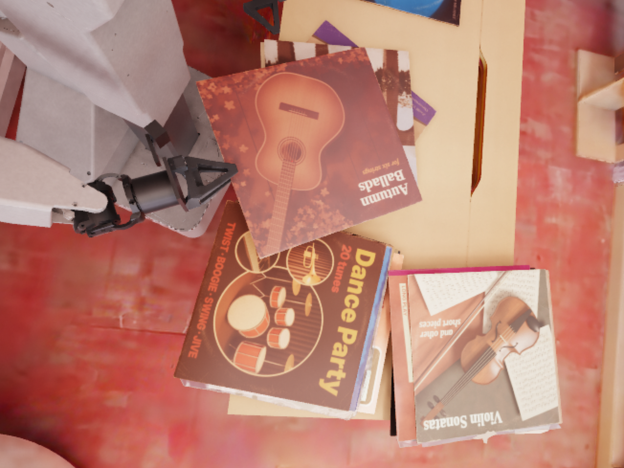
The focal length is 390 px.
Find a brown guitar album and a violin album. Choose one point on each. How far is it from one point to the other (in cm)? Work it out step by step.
Brown guitar album: pixel (342, 142), depth ≈ 69.6 cm
Violin album: pixel (478, 367), depth ≈ 76.1 cm
Gap in the image plane ≈ 50.1 cm
Depth gap = 76.1 - 69.6 = 6.5 cm
Distance = √(gap in the image plane² + depth gap²) = √(50.1² + 6.5²) = 50.5 cm
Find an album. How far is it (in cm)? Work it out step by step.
Position in the image: (246, 342)
Edge pixels: (200, 288), (366, 335)
Size in pixels = √((366 - 200)² + (335 - 288)²) = 173 px
Actual size ≈ 31.2 cm
Depth = focal length × actual size / size in pixels = 390 × 31.2 / 173 = 70.3 cm
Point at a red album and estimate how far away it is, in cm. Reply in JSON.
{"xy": [406, 379], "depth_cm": 73.1}
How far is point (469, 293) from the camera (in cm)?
77.4
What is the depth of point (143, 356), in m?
1.366
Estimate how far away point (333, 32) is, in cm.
83.5
